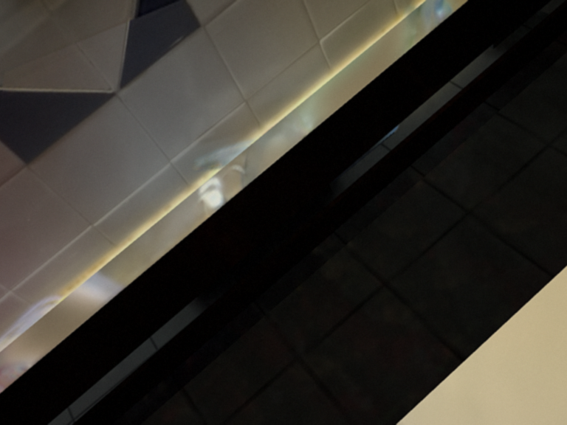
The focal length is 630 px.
From where the picture was taken, point <551, 169> is about 5.7 feet away.
The 3D distance between point <404, 291> and point <193, 421> comes to 2.2 feet.
The depth of point <193, 421> is 5.5 feet.
distance from point <551, 169> to point <424, 144> is roughly 1.2 feet
Seen from the camera, point <404, 291> lies at a depth of 5.5 feet.
In this image, the depth of point <538, 142> is roughly 5.9 feet.
